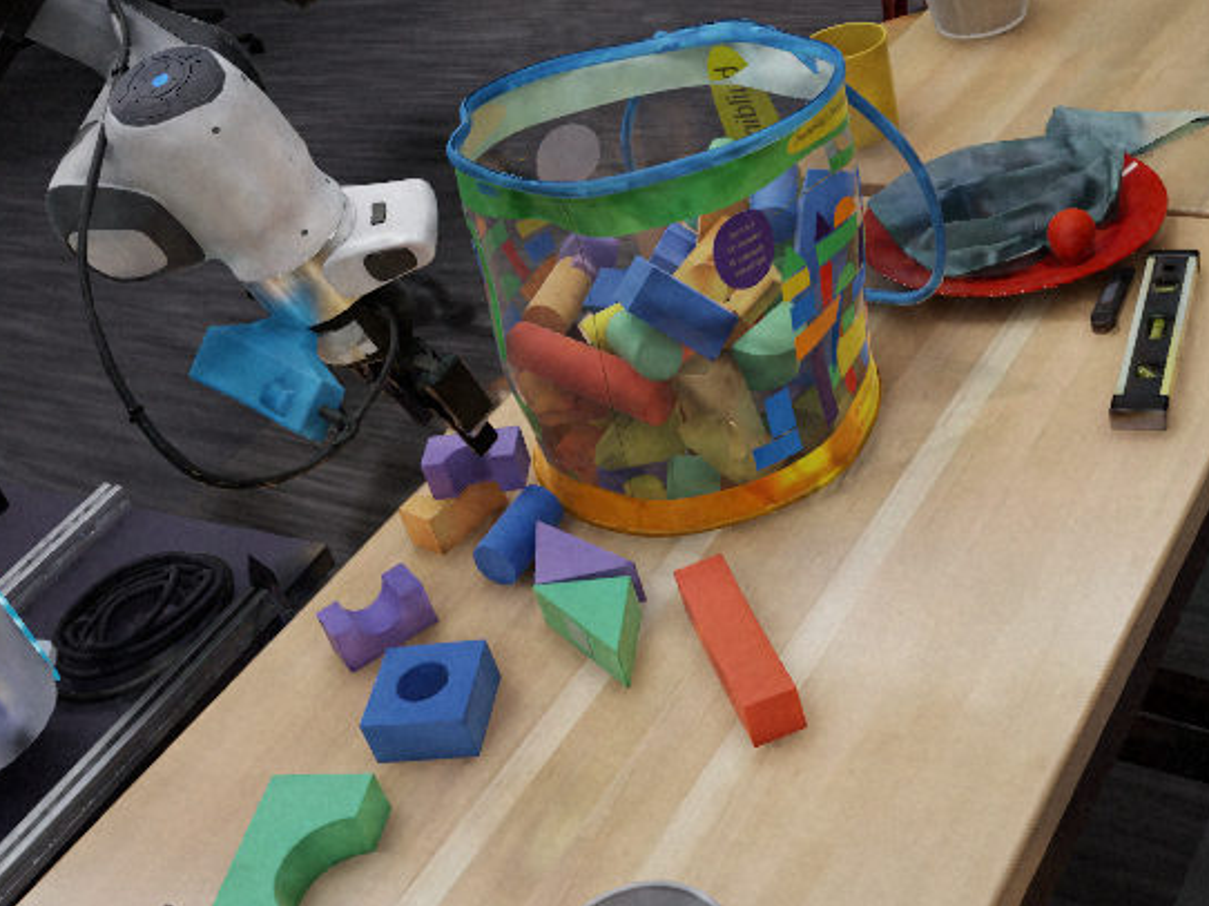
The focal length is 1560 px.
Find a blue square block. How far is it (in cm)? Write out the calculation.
Location: (436, 677)
Edge pixels: (365, 706), (494, 696)
Apparent size = √((494 - 365)² + (706 - 696)²) = 129 px
True size ≈ 8.9 cm
Depth = focal length × true size / apparent size = 1560 × 8.9 / 129 = 107.6 cm
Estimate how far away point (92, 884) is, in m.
1.049
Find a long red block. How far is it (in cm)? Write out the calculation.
Location: (699, 588)
Edge pixels: (711, 663), (766, 636)
Apparent size = √((766 - 711)² + (663 - 636)²) = 61 px
True size ≈ 4.2 cm
Depth = focal length × true size / apparent size = 1560 × 4.2 / 61 = 107.4 cm
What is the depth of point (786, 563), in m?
1.127
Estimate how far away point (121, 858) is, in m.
1.062
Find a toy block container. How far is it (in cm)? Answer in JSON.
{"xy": [705, 324], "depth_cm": 107.7}
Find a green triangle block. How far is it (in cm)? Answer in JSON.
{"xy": [610, 617], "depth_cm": 107.2}
